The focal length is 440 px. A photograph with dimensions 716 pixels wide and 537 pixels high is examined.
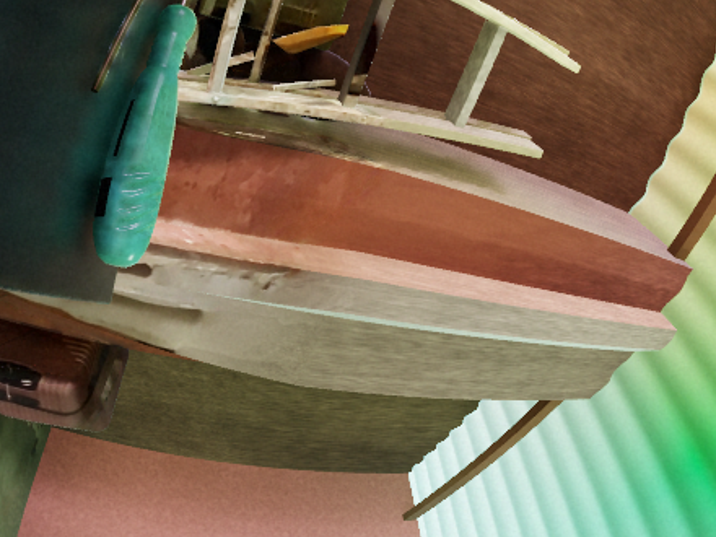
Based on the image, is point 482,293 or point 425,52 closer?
point 482,293

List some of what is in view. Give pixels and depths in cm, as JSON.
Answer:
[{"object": "teal handled screwdriver", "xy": [135, 165], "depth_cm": 15.1}]

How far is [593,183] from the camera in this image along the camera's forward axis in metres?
1.625

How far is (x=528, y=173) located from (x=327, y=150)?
0.923 metres

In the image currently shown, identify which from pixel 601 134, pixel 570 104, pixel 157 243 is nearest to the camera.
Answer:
pixel 157 243

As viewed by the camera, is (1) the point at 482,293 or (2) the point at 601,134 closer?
(1) the point at 482,293

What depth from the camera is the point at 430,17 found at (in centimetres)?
113.2

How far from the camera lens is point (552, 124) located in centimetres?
142.5

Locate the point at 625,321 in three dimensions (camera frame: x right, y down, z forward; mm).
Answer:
(915, 198, 1316)

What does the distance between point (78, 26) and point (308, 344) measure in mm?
1176

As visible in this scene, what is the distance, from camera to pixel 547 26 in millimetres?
1188

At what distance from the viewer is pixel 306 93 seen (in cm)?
91.9

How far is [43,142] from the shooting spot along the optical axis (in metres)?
0.089

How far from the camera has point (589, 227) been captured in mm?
1218

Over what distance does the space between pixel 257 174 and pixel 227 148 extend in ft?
0.290

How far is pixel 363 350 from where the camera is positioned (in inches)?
50.52

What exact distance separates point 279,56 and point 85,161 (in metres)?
0.970

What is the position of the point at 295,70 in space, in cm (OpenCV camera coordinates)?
(-14.5, -47.6, 98.0)
